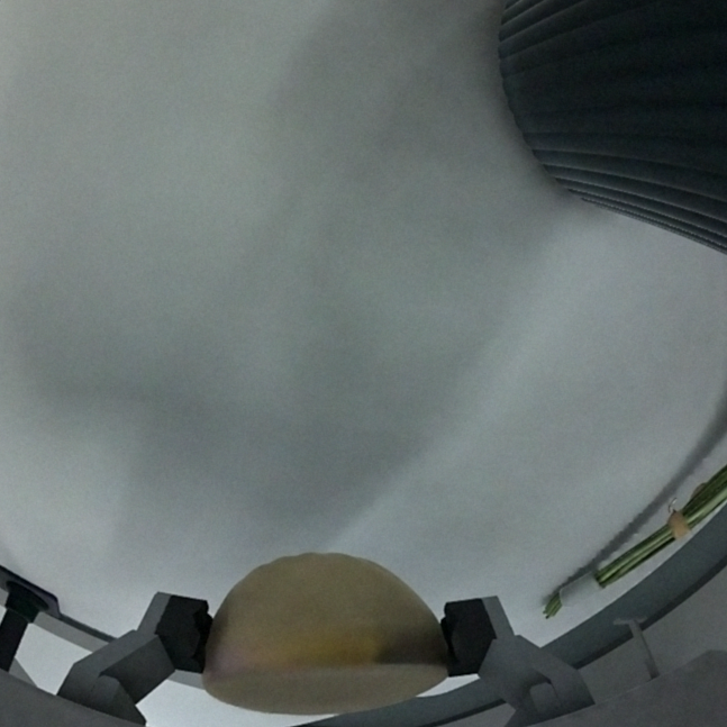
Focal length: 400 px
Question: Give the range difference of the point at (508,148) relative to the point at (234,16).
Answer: Around 2.8 cm.

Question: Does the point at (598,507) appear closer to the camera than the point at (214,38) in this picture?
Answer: No.

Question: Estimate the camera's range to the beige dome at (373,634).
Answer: Around 8.1 cm.

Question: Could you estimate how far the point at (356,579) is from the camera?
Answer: Around 9.7 cm.

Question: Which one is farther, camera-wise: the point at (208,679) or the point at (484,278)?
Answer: The point at (484,278).

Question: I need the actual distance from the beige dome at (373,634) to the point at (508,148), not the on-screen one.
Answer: Around 14.7 cm.

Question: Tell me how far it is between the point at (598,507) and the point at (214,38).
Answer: Around 30.5 cm.

